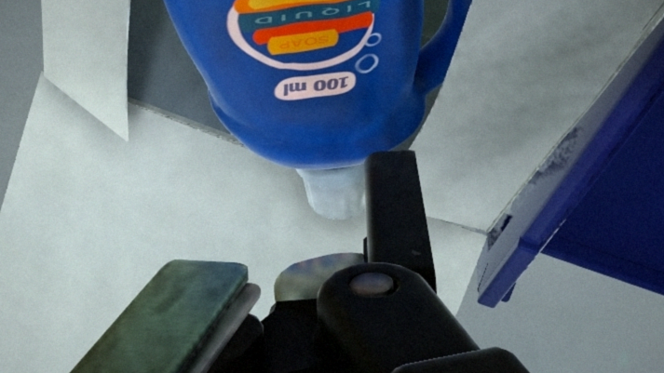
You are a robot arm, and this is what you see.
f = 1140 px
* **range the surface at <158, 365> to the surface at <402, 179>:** 5.9 cm.
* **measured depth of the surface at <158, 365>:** 10.5 cm.
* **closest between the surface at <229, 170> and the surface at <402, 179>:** The surface at <402, 179>.
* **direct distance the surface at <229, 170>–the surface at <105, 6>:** 8.2 cm.
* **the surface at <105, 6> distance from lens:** 26.4 cm.
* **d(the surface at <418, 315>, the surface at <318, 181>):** 18.8 cm.
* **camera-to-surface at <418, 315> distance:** 11.7 cm.
